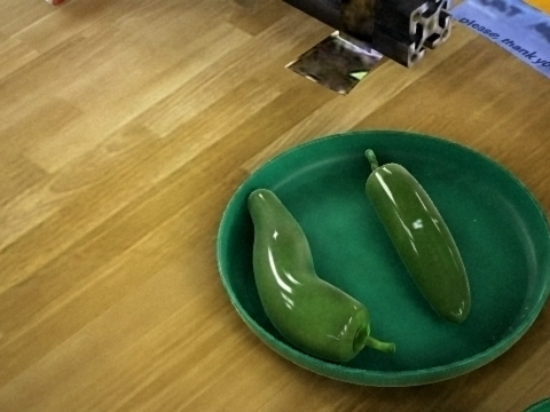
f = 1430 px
[request] Work out how far the surface at (416, 223) is from the surface at (217, 298).
[reply] The distance is about 11.7 cm.
[request] Compute the depth of the surface at (300, 371) in camera coordinates.
[reply] 75.0 cm.
[request] Does the small green vegetable at (433, 248) appear deeper in the image than the surface at (470, 80)?
[reply] no
[request] The surface at (228, 181) — depth?
[reply] Its depth is about 85.1 cm.
[request] Quick one: depth of the surface at (346, 235)?
[reply] The depth is 81.4 cm.
[request] Depth estimate for the surface at (416, 223), please.
[reply] Depth: 78.1 cm.
